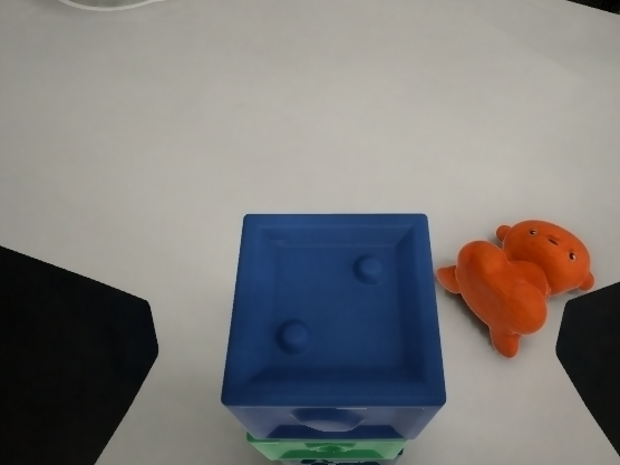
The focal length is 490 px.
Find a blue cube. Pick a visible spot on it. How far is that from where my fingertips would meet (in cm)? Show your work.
Where the fingertips would meet: at (357, 324), depth ≈ 8.9 cm
Blue cube: at (315, 370), depth ≈ 12.0 cm
Forward = object depth − fingertip depth = 12.0 − 8.9 = 3.1 cm
Right of the fingertips ≈ -1.0 cm
Down from the fingertips ≈ 1.7 cm
Total distance = √(forward² + right² + down²) = √(3.1² + (-1.0)² + 1.7²) = 3.7 cm
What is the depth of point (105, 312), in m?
0.07
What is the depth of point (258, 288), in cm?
13.0
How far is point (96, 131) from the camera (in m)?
0.37
